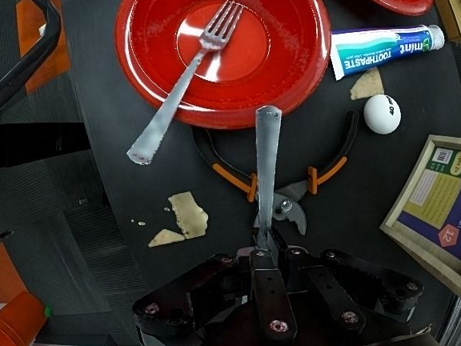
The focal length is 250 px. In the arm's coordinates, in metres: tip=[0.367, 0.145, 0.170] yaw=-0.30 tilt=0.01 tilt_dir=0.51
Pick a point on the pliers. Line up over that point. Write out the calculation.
Pliers: pixel (288, 209)
Going straight down, the gripper lands at: (249, 208)
Error right in the image: about 0.037 m
Error up in the image: about 0.002 m
Image right, in the arm's axes = (cos(yaw), sin(yaw)) = (cos(-0.30), sin(-0.30)) = (0.955, -0.296)
Image up, in the arm's axes = (-sin(yaw), cos(yaw)) = (0.296, 0.955)
Move = error right * image right + error up * image up = 0.037 * (0.955, -0.296) + 0.002 * (0.296, 0.955) = (0.036, -0.009) m
Target = tip + move = (0.367, 0.145) + (0.036, -0.009) = (0.403, 0.136) m
Distance to move = sqrt(0.036^2 + (-0.009)^2) = 0.037 m
Lined up to begin with (within 0.02 m)? 0.037 >= 0.02, so no
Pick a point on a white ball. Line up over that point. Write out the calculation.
White ball: pixel (376, 107)
Going straight down, the gripper lands at: (249, 208)
Error right in the image: about 0.118 m
Error up in the image: about 0.105 m
Image right, in the arm's axes = (cos(yaw), sin(yaw)) = (cos(-0.30), sin(-0.30)) = (0.955, -0.296)
Image up, in the arm's axes = (-sin(yaw), cos(yaw)) = (0.296, 0.955)
Move = error right * image right + error up * image up = 0.118 * (0.955, -0.296) + 0.105 * (0.296, 0.955) = (0.144, 0.065) m
Target = tip + move = (0.367, 0.145) + (0.144, 0.065) = (0.511, 0.210) m
Distance to move = sqrt(0.144^2 + 0.065^2) = 0.158 m
Lined up to begin with (within 0.02 m)? 0.158 >= 0.02, so no
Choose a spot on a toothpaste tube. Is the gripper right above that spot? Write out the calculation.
Toothpaste tube: pixel (364, 45)
Going straight down, the gripper lands at: (249, 208)
Error right in the image: about 0.113 m
Error up in the image: about 0.168 m
Image right, in the arm's axes = (cos(yaw), sin(yaw)) = (cos(-0.30), sin(-0.30)) = (0.955, -0.296)
Image up, in the arm's axes = (-sin(yaw), cos(yaw)) = (0.296, 0.955)
Move = error right * image right + error up * image up = 0.113 * (0.955, -0.296) + 0.168 * (0.296, 0.955) = (0.158, 0.127) m
Target = tip + move = (0.367, 0.145) + (0.158, 0.127) = (0.525, 0.272) m
Distance to move = sqrt(0.158^2 + 0.127^2) = 0.203 m
Lined up (within 0.02 m)? 0.203 >= 0.02, so no
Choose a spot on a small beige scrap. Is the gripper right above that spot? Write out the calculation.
Small beige scrap: pixel (372, 75)
Going straight down, the gripper lands at: (249, 208)
Error right in the image: about 0.139 m
Error up in the image: about 0.144 m
Image right, in the arm's axes = (cos(yaw), sin(yaw)) = (cos(-0.30), sin(-0.30)) = (0.955, -0.296)
Image up, in the arm's axes = (-sin(yaw), cos(yaw)) = (0.296, 0.955)
Move = error right * image right + error up * image up = 0.139 * (0.955, -0.296) + 0.144 * (0.296, 0.955) = (0.175, 0.096) m
Target = tip + move = (0.367, 0.145) + (0.175, 0.096) = (0.542, 0.241) m
Distance to move = sqrt(0.175^2 + 0.096^2) = 0.200 m
Lined up (within 0.02 m)? 0.200 >= 0.02, so no
